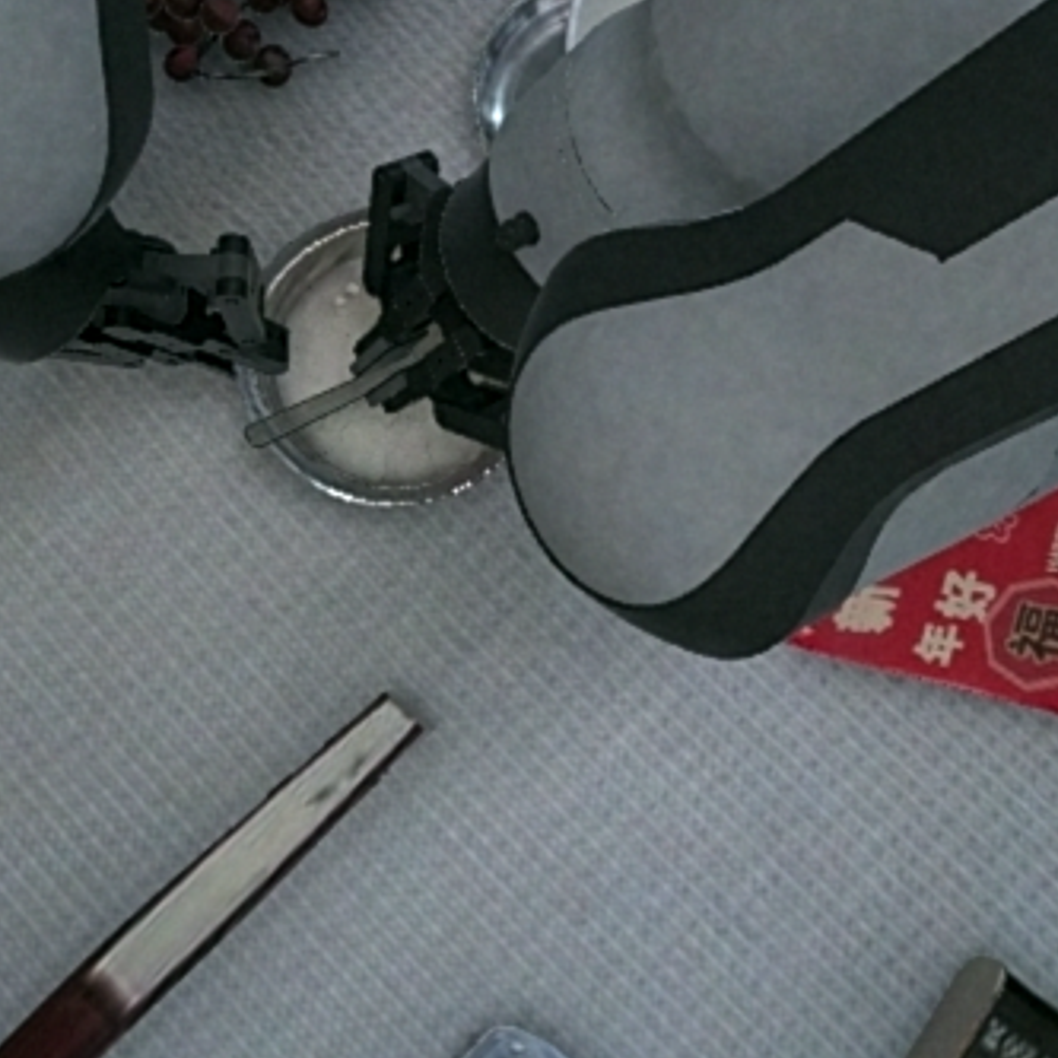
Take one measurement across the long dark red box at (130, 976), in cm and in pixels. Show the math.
True span ≈ 3.3 cm
Edge pixels: (98, 944), (156, 1003)
Apparent span = √((156 − 98)² + (1003 − 944)²) = 83 px
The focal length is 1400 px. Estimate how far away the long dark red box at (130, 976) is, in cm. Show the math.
Distance = focal length × true span ÷ apparent span = 1400 × 3.3 ÷ 83 = 55.7 cm
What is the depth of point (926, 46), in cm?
31.7
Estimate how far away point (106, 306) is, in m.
0.518
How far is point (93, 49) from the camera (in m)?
0.301
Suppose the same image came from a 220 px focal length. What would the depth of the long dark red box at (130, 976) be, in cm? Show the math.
Distance = focal length × true span ÷ apparent span = 220 × 3.3 ÷ 83 = 8.7 cm
